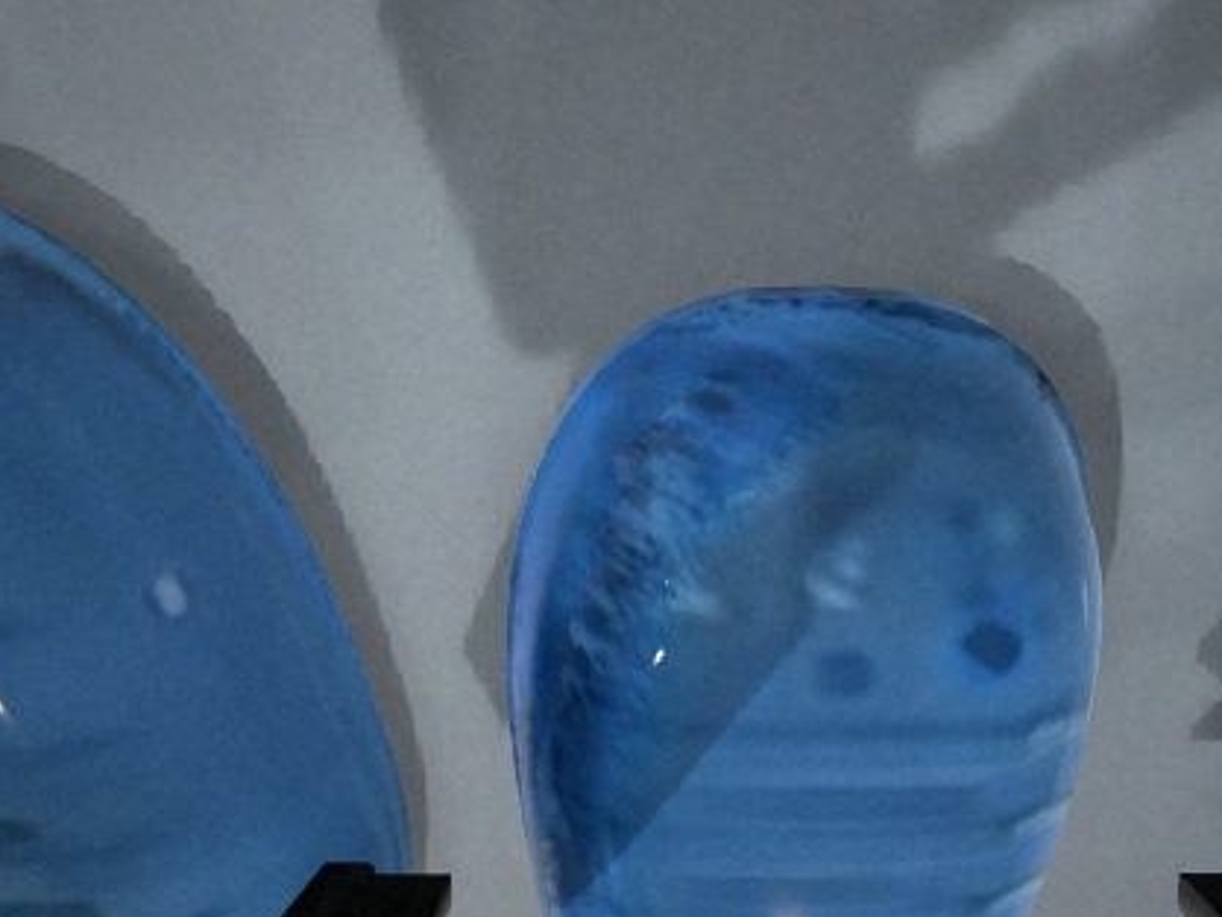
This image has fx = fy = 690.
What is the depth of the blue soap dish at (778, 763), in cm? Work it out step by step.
Actual size ≈ 4.8 cm
Opposite edges: (509, 710), (1089, 710)
Size in the image = 1089 − 509 = 580 px
Distance = focal length × actual size / size in the image = 690 × 4.8 / 580 = 5.7 cm
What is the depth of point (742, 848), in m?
0.058
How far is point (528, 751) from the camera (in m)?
0.063
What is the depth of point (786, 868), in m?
0.059
